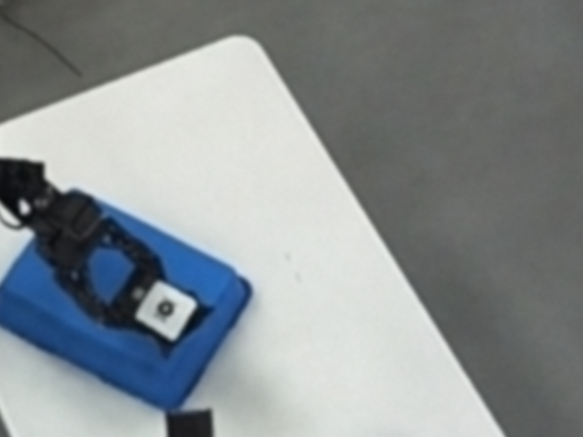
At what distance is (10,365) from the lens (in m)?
2.078

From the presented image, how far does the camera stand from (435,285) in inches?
120.33

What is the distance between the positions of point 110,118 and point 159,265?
17.46 inches

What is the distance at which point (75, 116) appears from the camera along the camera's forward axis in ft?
7.522

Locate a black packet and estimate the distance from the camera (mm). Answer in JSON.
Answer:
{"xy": [167, 308], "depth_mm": 1881}

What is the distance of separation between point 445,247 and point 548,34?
62.1cm

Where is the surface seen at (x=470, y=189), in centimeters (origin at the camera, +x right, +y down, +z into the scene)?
(38.1, -6.2, 317.9)

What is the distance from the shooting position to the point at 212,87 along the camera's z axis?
91.99 inches

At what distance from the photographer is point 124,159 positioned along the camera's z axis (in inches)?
88.95

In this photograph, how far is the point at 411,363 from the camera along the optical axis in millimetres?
2118

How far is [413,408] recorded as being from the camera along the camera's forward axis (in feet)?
6.832

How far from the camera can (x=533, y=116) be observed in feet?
10.774

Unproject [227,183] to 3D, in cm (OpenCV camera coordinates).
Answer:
(-9.5, -5.2, 225.0)
